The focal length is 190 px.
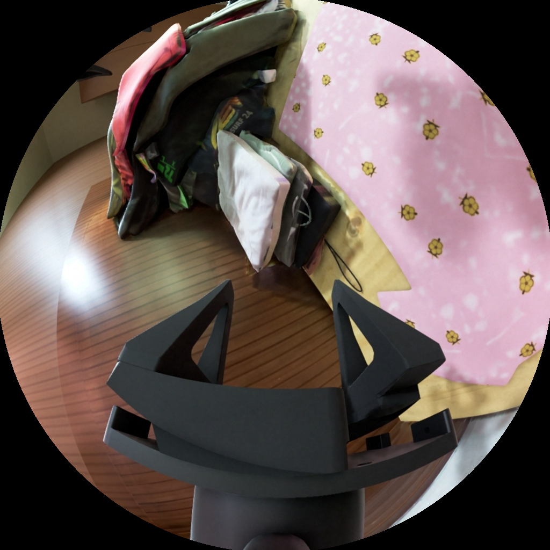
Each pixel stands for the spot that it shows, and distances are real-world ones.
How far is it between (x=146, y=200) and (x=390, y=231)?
0.585 metres

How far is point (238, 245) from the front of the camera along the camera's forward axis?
0.491 meters

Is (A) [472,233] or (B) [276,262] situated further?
(B) [276,262]

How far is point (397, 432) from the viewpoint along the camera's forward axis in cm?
24.9

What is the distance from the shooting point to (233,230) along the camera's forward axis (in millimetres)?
518

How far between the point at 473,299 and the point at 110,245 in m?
0.791

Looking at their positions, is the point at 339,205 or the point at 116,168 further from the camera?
the point at 116,168

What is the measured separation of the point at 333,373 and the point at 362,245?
0.257 meters

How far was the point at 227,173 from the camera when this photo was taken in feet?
1.161

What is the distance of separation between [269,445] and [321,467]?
12 millimetres

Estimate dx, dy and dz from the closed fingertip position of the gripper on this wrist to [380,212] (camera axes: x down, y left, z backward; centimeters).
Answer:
(-9.3, -13.9, -10.7)

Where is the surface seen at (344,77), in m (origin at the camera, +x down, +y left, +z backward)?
(-0.285, -0.100, -0.157)

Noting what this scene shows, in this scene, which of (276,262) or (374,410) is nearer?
(374,410)

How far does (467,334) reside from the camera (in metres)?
0.143

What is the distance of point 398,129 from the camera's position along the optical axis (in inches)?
5.76

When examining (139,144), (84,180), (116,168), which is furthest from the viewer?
(84,180)

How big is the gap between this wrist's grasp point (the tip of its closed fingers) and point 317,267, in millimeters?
304

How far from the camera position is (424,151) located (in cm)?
13.5

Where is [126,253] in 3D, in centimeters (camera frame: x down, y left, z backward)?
(-5.9, 41.5, -42.2)

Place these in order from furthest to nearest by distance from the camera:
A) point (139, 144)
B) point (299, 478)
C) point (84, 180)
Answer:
point (84, 180) > point (139, 144) > point (299, 478)

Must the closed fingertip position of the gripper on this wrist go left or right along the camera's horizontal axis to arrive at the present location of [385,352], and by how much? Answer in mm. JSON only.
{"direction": "right", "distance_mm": 32}

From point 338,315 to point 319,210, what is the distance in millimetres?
226

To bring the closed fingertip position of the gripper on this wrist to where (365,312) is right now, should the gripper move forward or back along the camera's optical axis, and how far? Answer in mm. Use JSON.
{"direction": "back", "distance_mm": 49}

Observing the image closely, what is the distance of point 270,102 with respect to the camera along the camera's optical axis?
1.047ft

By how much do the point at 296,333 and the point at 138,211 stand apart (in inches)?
21.00

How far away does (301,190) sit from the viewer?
0.913ft

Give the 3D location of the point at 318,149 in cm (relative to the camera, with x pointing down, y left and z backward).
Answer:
(-21.4, -7.4, -27.3)
